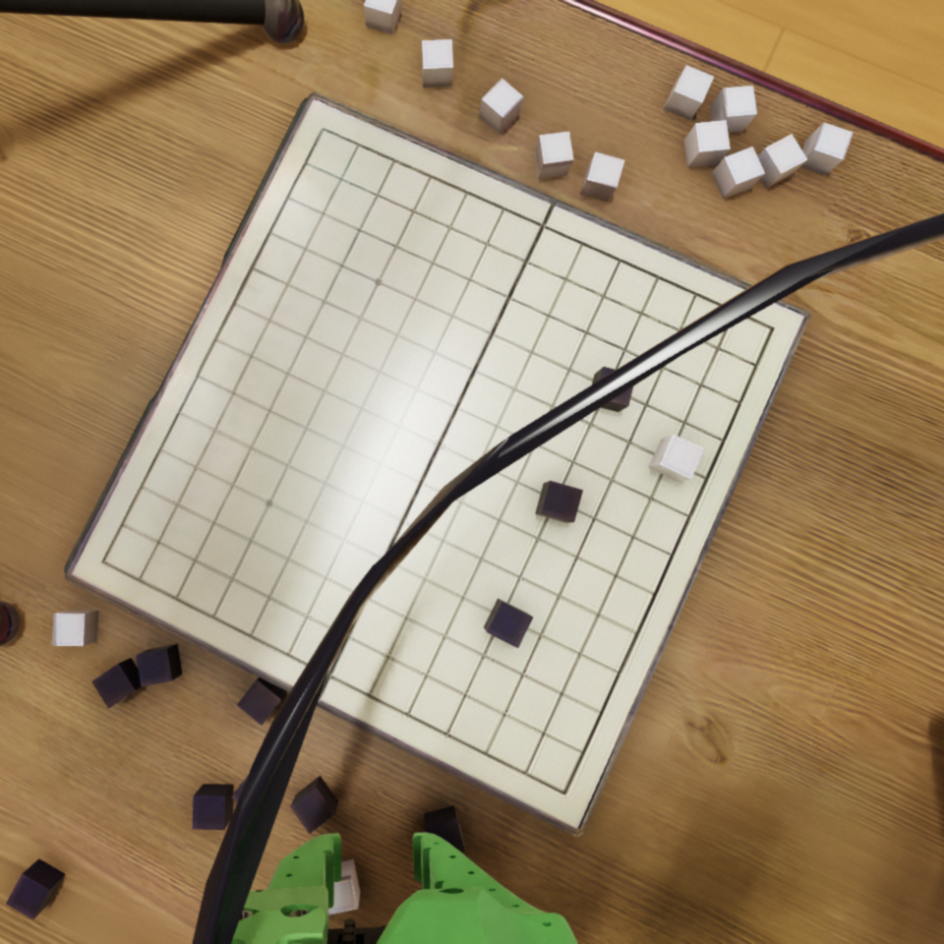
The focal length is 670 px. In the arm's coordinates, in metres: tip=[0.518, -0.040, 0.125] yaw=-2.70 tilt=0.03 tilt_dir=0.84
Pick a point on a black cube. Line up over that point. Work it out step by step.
Black cube: pixel (551, 502)
Going straight down, the gripper lands at: (372, 790)
Error right in the image ~ 0.058 m
Error up in the image ~ 0.097 m
Image right, in the arm's axes = (cos(yaw), sin(yaw)) = (cos(-2.70), sin(-2.70)) = (-0.904, -0.427)
Image up, in the arm's axes = (-sin(yaw), cos(yaw)) = (0.427, -0.904)
Move = error right * image right + error up * image up = 0.058 * (-0.904, -0.427) + 0.097 * (0.427, -0.904) = (-0.011, -0.112) m
Goal = tip + move = (0.518, -0.040) + (-0.011, -0.112) = (0.507, -0.152) m
Length of the move = sqrt((-0.011)**2 + (-0.112)**2) = 0.113 m
Lined up already (within 0.02 m)? 0.113 >= 0.02, so no
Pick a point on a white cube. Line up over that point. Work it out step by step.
White cube: pixel (723, 108)
Going straight down, the gripper lands at: (372, 790)
Error right in the image ~ 0.125 m
Error up in the image ~ 0.238 m
Image right, in the arm's axes = (cos(yaw), sin(yaw)) = (cos(-2.70), sin(-2.70)) = (-0.904, -0.427)
Image up, in the arm's axes = (-sin(yaw), cos(yaw)) = (0.427, -0.904)
Move = error right * image right + error up * image up = 0.125 * (-0.904, -0.427) + 0.238 * (0.427, -0.904) = (-0.011, -0.269) m
Goal = tip + move = (0.518, -0.040) + (-0.011, -0.269) = (0.507, -0.309) m
Length of the move = sqrt((-0.011)**2 + (-0.269)**2) = 0.269 m
Lined up already (within 0.02 m)? 0.269 >= 0.02, so no
